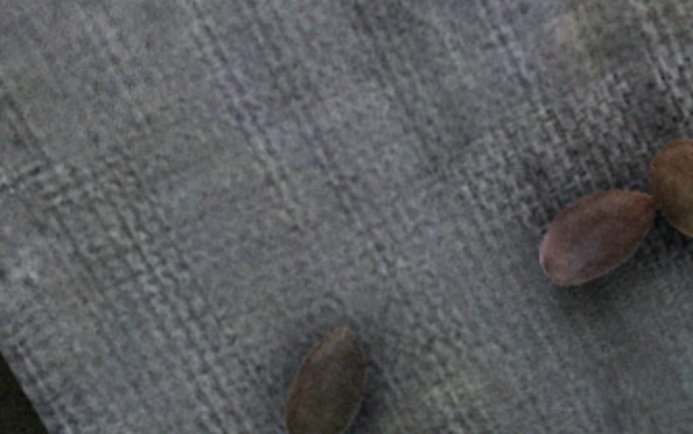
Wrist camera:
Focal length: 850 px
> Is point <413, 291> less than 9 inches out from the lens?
yes
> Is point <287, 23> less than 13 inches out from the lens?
yes
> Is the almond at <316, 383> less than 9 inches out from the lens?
yes
